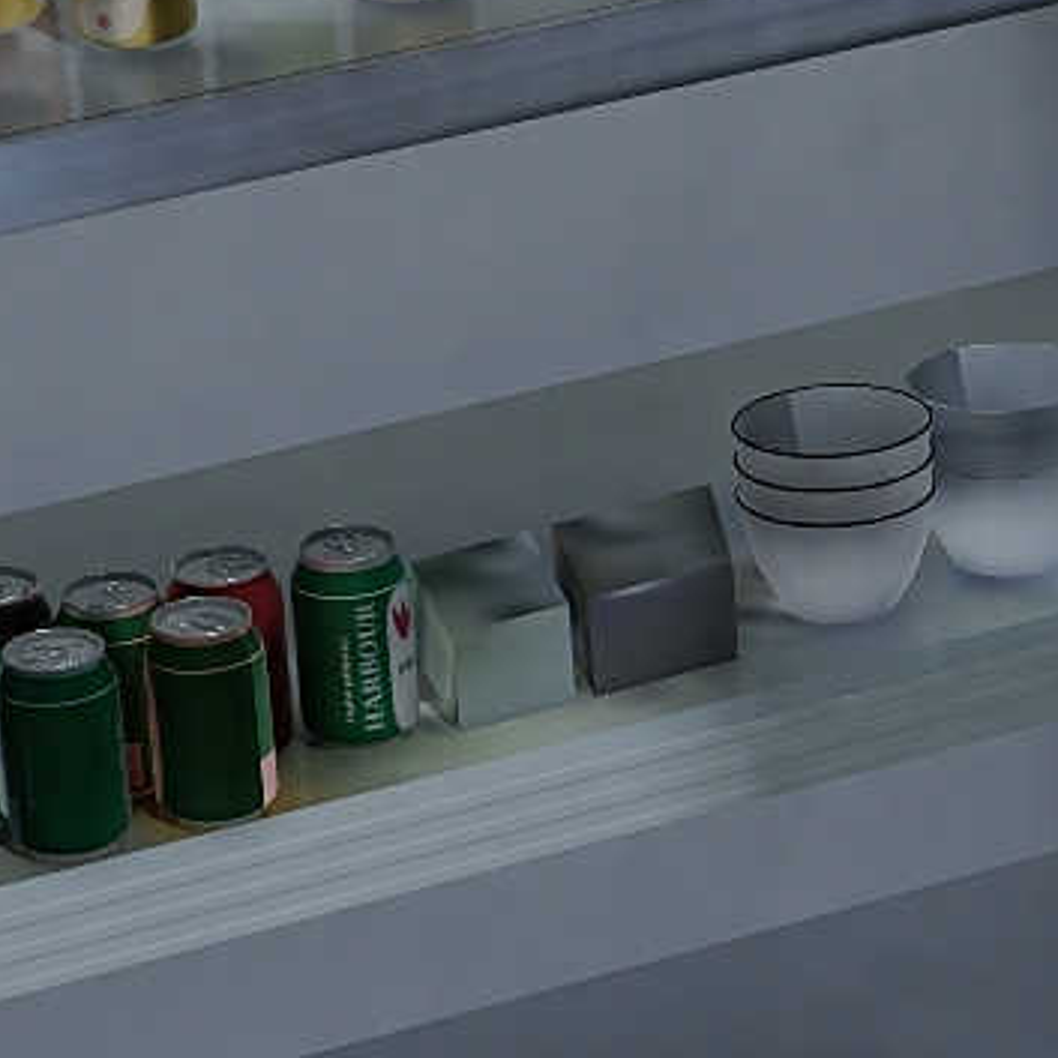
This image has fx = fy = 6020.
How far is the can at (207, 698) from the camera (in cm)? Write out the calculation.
Actual size ~ 12.5 cm
Edges: (198, 597), (219, 826)
Size in the image = sqrt((219 - 198)**2 + (826 - 597)**2) = 230 px
Depth = focal length * actual size / size in the image = 6020 * 12.5 / 230 = 327.2 cm
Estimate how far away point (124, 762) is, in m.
3.234
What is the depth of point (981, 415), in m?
3.431
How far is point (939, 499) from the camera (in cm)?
347.1
